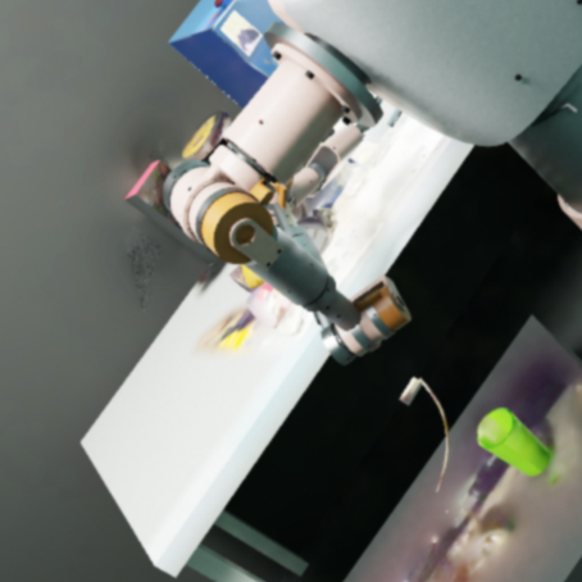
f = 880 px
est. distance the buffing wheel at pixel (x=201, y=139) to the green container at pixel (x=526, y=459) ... 0.9 metres.
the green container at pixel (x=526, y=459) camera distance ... 1.7 metres.
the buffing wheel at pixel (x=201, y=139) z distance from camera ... 1.9 metres.
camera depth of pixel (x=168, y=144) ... 2.2 metres.
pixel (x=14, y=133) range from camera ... 2.0 metres.
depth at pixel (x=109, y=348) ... 2.2 metres.
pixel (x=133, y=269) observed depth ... 2.2 metres.
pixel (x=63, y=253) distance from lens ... 2.1 metres.
